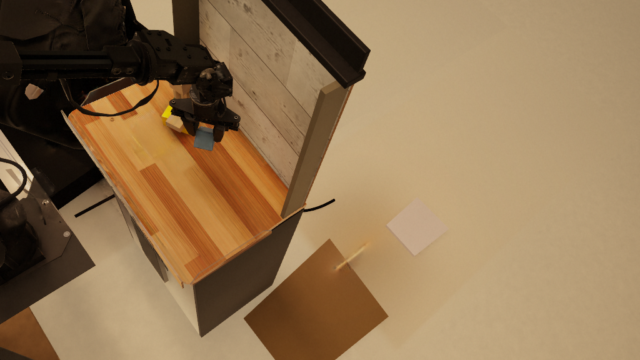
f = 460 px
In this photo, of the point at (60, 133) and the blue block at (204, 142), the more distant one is the point at (60, 133).
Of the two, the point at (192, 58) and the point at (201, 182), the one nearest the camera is the point at (192, 58).
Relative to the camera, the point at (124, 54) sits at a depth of 481 millimeters.
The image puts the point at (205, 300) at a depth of 886 millimeters.
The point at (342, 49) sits 512 millimeters from the camera.
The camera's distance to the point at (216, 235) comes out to 771 millimeters.
